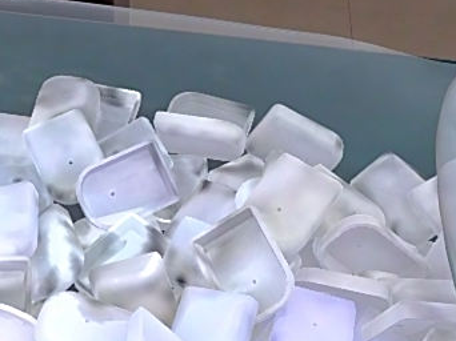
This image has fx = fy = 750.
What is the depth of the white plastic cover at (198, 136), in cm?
25.8
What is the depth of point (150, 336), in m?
0.20
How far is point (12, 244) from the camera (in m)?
0.23
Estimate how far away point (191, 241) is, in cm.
22.2
